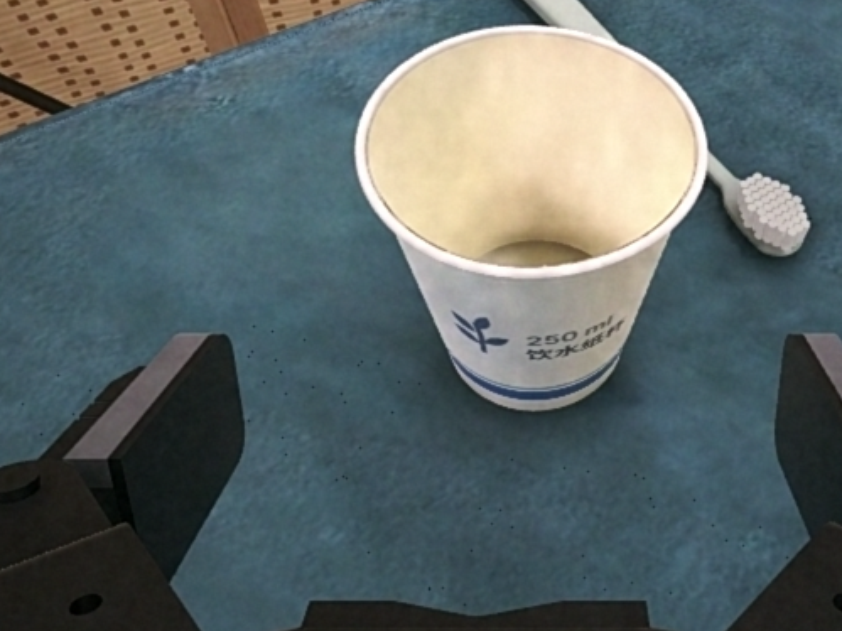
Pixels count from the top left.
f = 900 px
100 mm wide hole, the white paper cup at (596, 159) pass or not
yes
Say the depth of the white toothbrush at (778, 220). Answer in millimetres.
roughly 273 mm
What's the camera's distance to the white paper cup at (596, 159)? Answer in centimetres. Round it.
roughly 24 cm
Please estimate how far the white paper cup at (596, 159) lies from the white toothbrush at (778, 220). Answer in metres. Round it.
roughly 0.07 m
